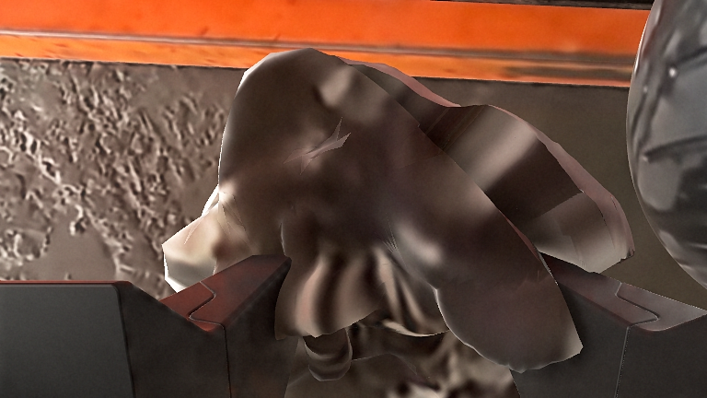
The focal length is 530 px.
Q1. What's the depth to the spot at pixel (232,238), in inches?
A1. around 4.0 inches

Q2. depth of the spot at pixel (405,224)
[inches]
A2. around 3.6 inches

Q3. How far into the scene is the spot at pixel (462,337), counting from the camera, in inches?
A3. around 3.1 inches

Q4. Which has the larger distance to the camera, the spot at pixel (199,111) or the spot at pixel (478,359)?
A4. the spot at pixel (199,111)

Q5. please estimate depth for the spot at pixel (392,268)
[inches]
A5. around 3.9 inches

Q6. Depth of the spot at pixel (641,54) from the viewer, in inches?
A6. around 7.6 inches

Q7. Estimate the real-world distance between the spot at pixel (199,111) and the spot at pixel (462,337). [inches]
A7. around 12.3 inches

Q8. Please compute the straight-line distance between the spot at pixel (232,238) and the spot at pixel (405,224). [inches]
A8. around 1.4 inches

